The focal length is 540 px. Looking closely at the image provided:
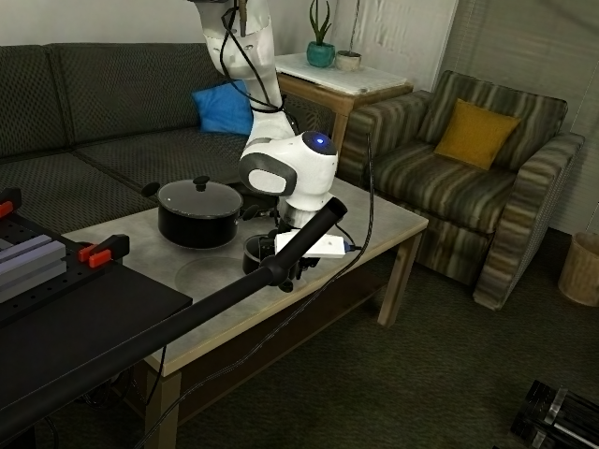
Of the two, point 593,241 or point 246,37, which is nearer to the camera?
point 246,37

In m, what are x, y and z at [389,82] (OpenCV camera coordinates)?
(0.446, -0.700, 2.655)

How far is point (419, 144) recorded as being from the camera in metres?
2.622

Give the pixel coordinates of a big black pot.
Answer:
[214,238]

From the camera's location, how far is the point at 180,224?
4.614 feet

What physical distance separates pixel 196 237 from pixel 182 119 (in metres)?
1.119

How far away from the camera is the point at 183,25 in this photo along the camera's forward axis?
254.3 cm

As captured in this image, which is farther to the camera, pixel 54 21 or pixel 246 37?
pixel 54 21

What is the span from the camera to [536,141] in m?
2.444

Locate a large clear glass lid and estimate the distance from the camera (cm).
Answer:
[213,194], 146.9 cm

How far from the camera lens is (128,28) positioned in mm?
2318

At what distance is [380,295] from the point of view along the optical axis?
7.296 ft

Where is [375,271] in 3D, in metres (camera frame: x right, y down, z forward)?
(0.338, 0.209, 2.384)

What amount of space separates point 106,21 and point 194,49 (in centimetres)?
38.1

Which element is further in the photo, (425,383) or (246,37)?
(425,383)

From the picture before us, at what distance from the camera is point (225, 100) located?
2378 mm

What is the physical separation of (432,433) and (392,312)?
19.34 inches

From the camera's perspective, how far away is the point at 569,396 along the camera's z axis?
5.262 ft

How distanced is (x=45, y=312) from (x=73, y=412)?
0.913 metres
